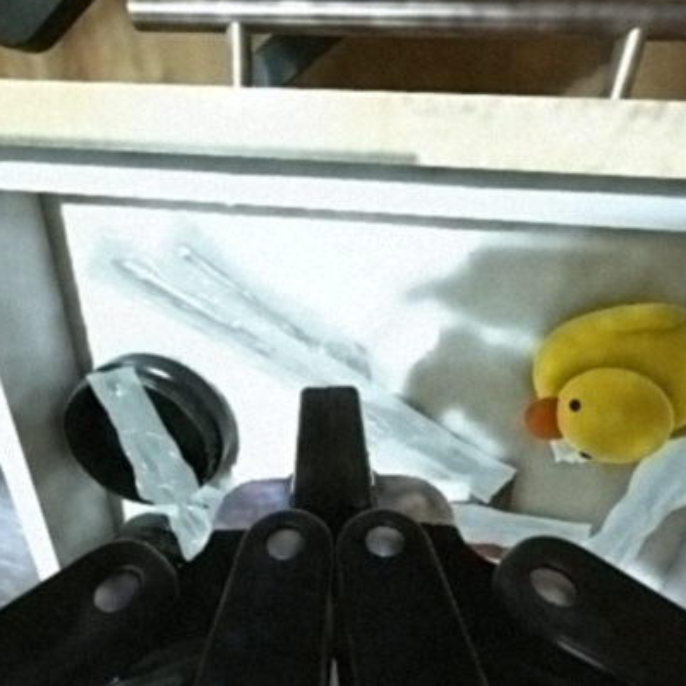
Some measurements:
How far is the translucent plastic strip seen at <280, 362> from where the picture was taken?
9.4 inches.
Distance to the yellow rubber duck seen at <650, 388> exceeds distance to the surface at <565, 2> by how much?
1.2 inches.
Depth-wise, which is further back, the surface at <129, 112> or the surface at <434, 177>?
The surface at <434, 177>.
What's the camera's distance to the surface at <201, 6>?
5.9 inches.
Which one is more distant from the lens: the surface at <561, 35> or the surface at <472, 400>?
The surface at <472, 400>.
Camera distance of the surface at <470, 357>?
9.3 inches.
